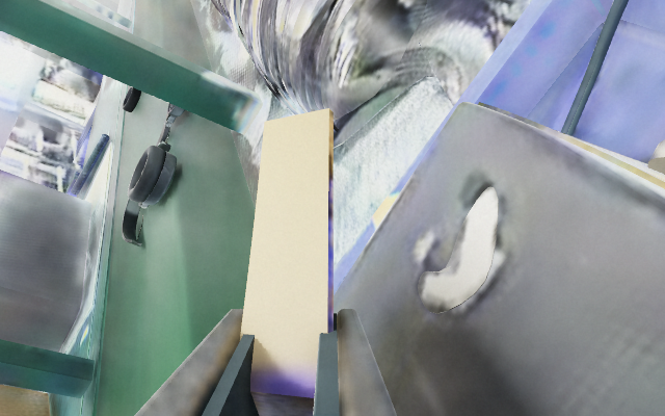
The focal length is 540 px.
1. Give the straight-line distance between the dark cord and the tool tip.
A) 223mm
B) 798mm
C) 118mm
D) 422mm
A
